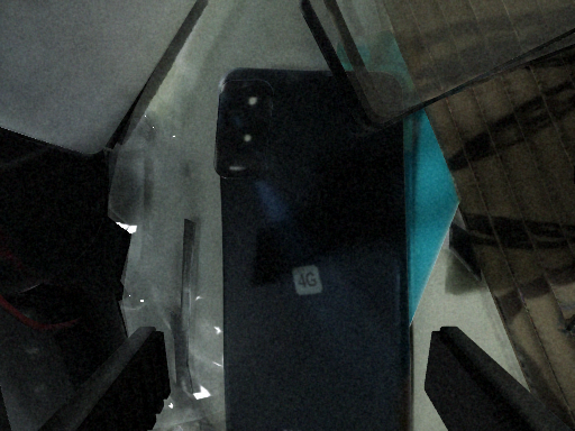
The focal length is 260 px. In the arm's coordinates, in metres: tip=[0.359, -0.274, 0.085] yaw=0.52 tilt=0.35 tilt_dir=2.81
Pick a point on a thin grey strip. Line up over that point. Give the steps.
Thin grey strip: pixel (178, 331)
Where the gripper would land: (307, 309)
Offset right in the picture ≈ -0.068 m
Offset up in the picture ≈ -0.020 m
Picture right, in the arm's axes = (cos(yaw), sin(yaw)) = (cos(0.52), sin(0.52)) = (0.868, 0.497)
Picture up, in the arm's axes = (-sin(yaw), cos(yaw)) = (-0.497, 0.868)
Move = offset right × picture right + offset up × picture up = -0.068 × (0.868, 0.497) + (-0.020) × (-0.497, 0.868) = (-0.049, -0.051) m
Goal = tip + move = (0.359, -0.274) + (-0.049, -0.051) = (0.310, -0.325) m
Distance to move = √((-0.049)² + (-0.051)²) = 0.071 m
Lined up already (within 0.02 m)? 0.071 ≥ 0.02, so no
